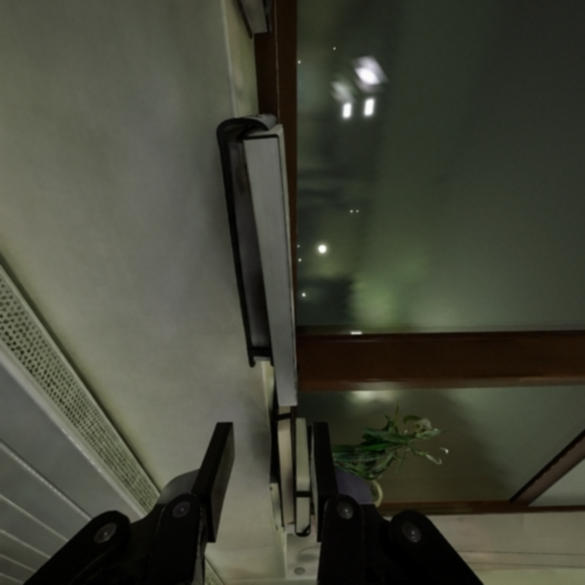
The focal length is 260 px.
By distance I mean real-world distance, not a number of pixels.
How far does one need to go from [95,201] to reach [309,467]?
12.11 inches

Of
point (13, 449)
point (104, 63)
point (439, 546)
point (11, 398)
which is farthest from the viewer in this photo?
point (13, 449)

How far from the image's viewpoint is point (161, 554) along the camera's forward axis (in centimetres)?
7.0

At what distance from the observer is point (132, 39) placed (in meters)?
0.134

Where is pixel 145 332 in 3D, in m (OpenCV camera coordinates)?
(-0.134, 0.036, 0.240)

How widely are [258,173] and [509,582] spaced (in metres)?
1.419

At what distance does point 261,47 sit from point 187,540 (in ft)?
1.106

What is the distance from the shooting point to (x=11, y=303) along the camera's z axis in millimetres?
199

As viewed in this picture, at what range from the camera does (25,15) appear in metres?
0.128

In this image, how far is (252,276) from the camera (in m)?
0.137

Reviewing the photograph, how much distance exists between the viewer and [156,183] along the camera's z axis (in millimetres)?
171

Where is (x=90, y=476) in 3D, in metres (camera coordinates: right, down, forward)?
(-0.223, 0.203, 0.290)

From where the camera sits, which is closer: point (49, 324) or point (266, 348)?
point (266, 348)

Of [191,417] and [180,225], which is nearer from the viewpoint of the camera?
[180,225]

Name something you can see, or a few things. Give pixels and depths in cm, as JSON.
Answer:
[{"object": "book", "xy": [266, 210], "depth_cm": 8.5}, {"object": "bamboo plant", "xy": [345, 452], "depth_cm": 51.4}, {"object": "black notebook", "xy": [301, 483], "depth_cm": 26.7}]

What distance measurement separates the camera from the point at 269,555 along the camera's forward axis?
2.073 ft

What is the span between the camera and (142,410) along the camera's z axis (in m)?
0.303

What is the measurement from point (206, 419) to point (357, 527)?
283 mm
